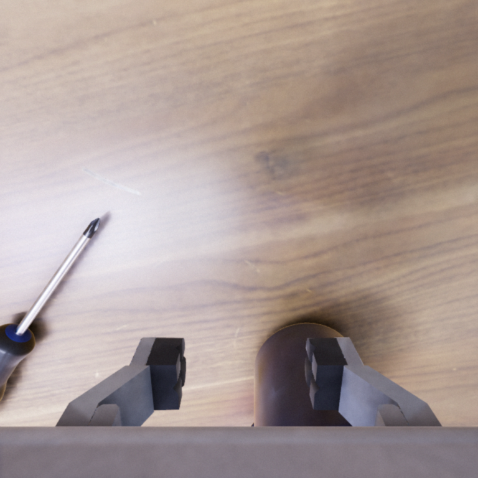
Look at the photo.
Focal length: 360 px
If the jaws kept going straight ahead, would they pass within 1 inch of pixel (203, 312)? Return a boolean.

False

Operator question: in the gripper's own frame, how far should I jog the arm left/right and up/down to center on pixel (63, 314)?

5.1 inches to the left, then 2.2 inches down

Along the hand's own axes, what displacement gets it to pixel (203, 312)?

1.1 inches to the left, then 2.1 inches down, then 4.6 inches forward

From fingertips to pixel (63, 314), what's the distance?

Around 7.1 inches

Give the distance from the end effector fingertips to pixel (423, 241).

Around 6.7 inches

